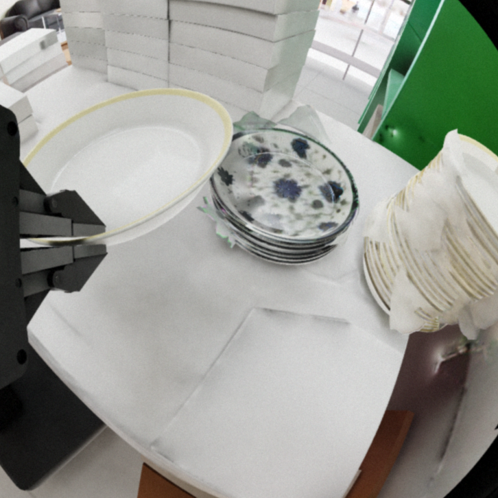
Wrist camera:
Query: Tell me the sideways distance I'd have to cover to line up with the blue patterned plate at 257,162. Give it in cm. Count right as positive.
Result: 12.3
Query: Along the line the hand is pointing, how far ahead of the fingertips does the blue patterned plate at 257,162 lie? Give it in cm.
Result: 20.3
